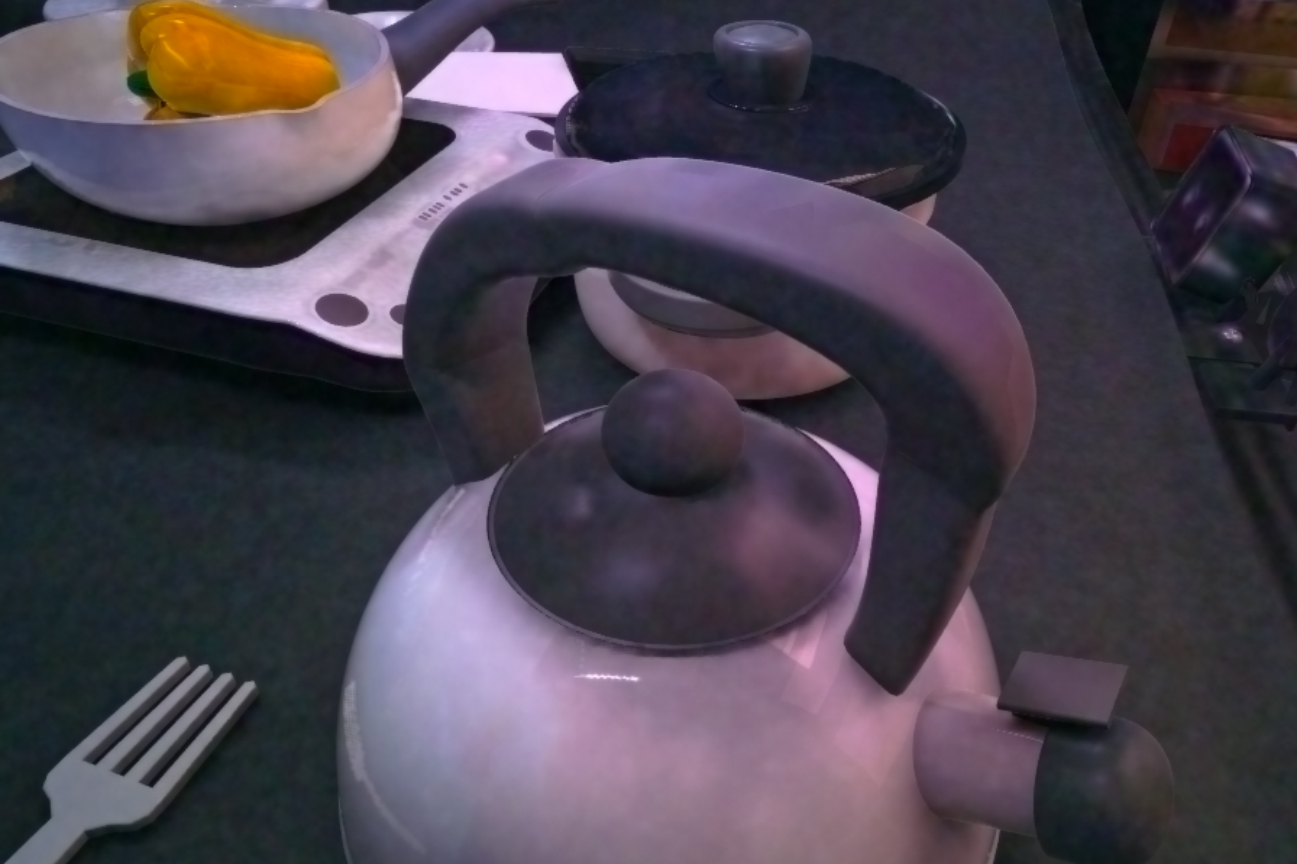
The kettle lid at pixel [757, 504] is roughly 1.5 inches across.
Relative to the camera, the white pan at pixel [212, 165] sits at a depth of 10.6 inches.
